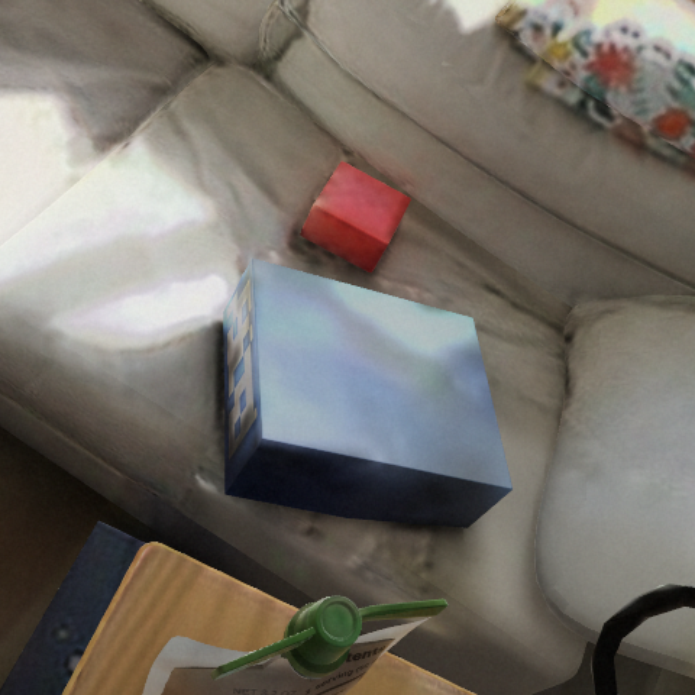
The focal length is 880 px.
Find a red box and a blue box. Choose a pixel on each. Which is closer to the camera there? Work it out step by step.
Red box: at (359, 200), depth ≈ 122.9 cm
Blue box: at (316, 401), depth ≈ 95.9 cm
Compare the depths: 95.9 < 122.9
Closer to the camera: blue box
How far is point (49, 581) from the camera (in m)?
1.223
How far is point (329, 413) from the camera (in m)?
0.957
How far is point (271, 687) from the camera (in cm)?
24.4
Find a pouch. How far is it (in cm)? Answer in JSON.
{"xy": [285, 665], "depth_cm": 23.7}
